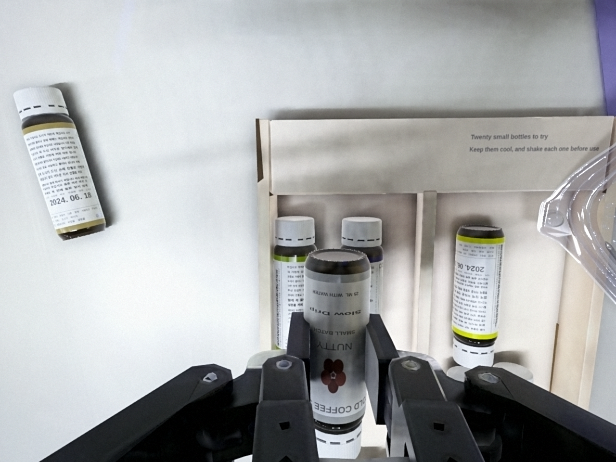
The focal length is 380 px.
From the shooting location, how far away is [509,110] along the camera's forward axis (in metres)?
0.213

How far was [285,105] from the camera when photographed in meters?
0.213

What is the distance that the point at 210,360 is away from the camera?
23.7cm

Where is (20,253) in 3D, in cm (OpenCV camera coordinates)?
(-17.0, 1.3, 22.6)

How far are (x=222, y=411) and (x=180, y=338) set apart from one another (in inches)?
6.03

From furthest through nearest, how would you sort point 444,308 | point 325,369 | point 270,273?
1. point 444,308
2. point 270,273
3. point 325,369

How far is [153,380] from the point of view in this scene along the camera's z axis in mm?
239

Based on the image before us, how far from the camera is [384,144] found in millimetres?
189

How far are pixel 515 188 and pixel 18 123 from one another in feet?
0.888

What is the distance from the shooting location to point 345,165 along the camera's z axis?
19.1 cm

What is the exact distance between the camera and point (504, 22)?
206mm

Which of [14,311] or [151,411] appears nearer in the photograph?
[151,411]

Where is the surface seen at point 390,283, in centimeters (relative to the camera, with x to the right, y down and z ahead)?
(4.9, 3.1, 22.7)

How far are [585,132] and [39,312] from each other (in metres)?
0.318

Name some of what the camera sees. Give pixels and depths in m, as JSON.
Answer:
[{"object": "yellow banded bottle", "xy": [478, 263], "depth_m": 0.200}]

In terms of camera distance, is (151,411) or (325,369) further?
(325,369)

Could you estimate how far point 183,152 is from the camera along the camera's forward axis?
21.7 cm

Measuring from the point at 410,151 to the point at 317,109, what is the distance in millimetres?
59
